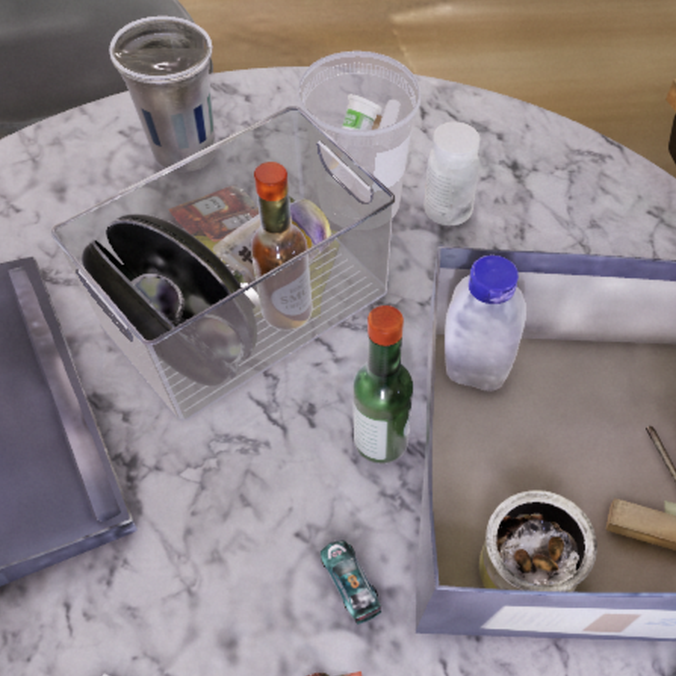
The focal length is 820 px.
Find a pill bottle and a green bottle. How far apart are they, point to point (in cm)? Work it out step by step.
Pill bottle: at (440, 206), depth ≈ 85.2 cm
Green bottle: at (381, 431), depth ≈ 67.6 cm
Offset across the image ≈ 24.7 cm
Depth offset = 85.2 - 67.6 = 17.6 cm
Total distance = √(offset across the image² + depth offset²) = √(24.7² + 17.6²) = 30.3 cm
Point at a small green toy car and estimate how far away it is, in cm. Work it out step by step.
Location: (351, 587)
Edge pixels: (331, 542), (370, 618)
Apparent span = √((370 - 331)² + (618 - 542)²) = 85 px
Physical span ≈ 7.2 cm
Distance = focal length × physical span / apparent span = 820 × 7.2 / 85 = 69.5 cm
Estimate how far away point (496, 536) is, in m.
0.66
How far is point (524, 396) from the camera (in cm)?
77.1
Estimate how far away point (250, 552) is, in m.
0.68
